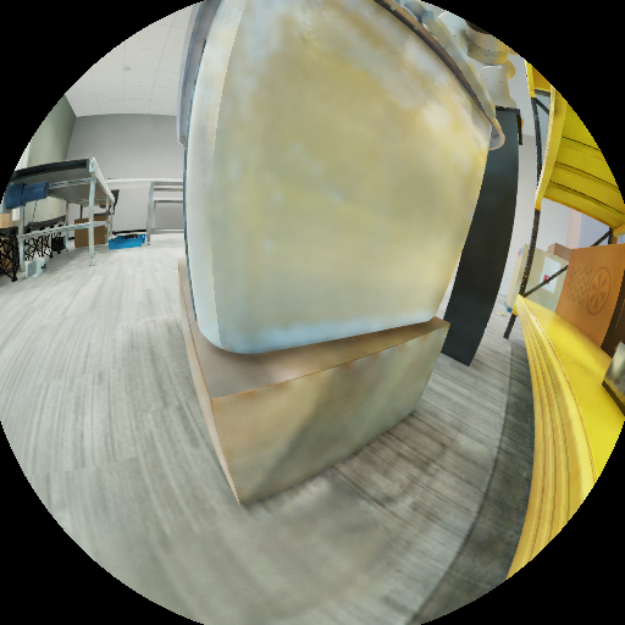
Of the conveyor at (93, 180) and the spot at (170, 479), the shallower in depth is the spot at (170, 479).
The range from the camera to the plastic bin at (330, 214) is 5.8 inches.
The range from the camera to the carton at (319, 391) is 7.2 inches.
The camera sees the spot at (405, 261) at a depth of 8.5 inches.
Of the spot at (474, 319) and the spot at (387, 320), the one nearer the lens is the spot at (387, 320).
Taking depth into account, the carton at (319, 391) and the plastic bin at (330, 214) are 5.5 inches apart.
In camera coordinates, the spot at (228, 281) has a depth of 5.5 inches.
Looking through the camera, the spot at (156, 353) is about 16.9 inches away.
